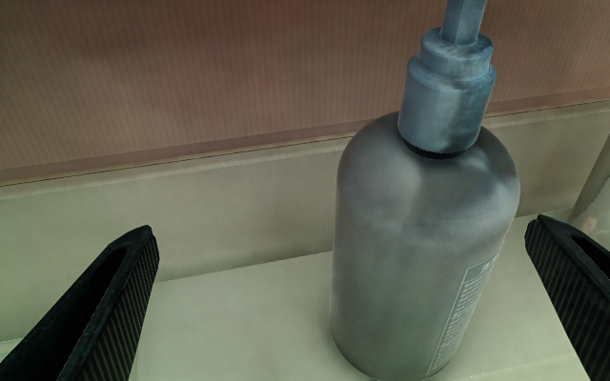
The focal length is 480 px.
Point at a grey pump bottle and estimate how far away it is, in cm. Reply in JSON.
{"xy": [386, 233], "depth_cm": 17.5}
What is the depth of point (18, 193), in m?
0.262
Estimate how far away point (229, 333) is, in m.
0.273
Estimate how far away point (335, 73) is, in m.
0.270
